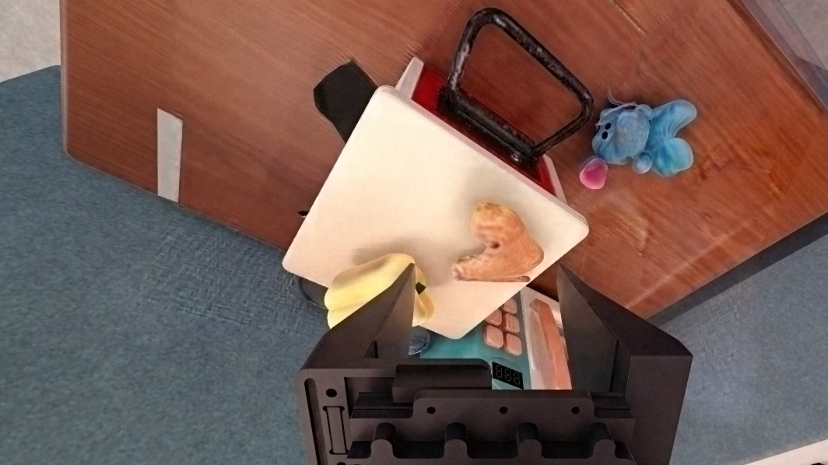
**I'd like to know the vertical offset, gripper frame, from my fingers' line to the blue toy animal @ (646,134).**
69 mm up

**After a 100 mm push forward along its pointing axis, is the end effector still shy of the blue toy animal @ (646,134)?**
no

**Is the blue toy animal @ (646,134) right of the gripper or left of it?**
right

**How far must the end effector travel sideways and vertically to aim directly at the surface at (436,335)?**
41 mm left / 130 mm down

**Check: the toy chicken wing @ (507,262) lies to the left of the end effector?**
no

**At what distance from the camera does the toy chicken wing @ (507,262) appear?**
206 mm

**How much do the fingers need to go left or right to get in line with the surface at (61,253)?**
310 mm left

**how much further forward from the fingertips to the surface at (61,253)**
70 mm

